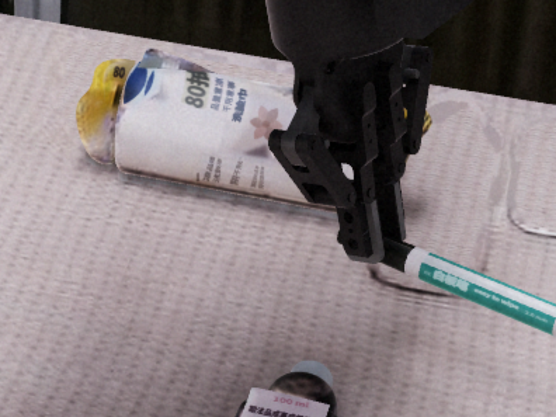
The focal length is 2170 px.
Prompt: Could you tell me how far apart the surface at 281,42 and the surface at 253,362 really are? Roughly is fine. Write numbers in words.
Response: Twenty centimetres.

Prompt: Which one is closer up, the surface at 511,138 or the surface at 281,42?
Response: The surface at 281,42.

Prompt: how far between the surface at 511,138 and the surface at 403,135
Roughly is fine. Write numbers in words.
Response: Twenty-six centimetres.

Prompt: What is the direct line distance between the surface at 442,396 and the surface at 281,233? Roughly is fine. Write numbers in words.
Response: Seventeen centimetres.

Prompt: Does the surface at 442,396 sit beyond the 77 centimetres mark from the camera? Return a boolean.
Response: True

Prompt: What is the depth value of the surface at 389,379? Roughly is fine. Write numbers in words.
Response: One hundred twenty-one centimetres.

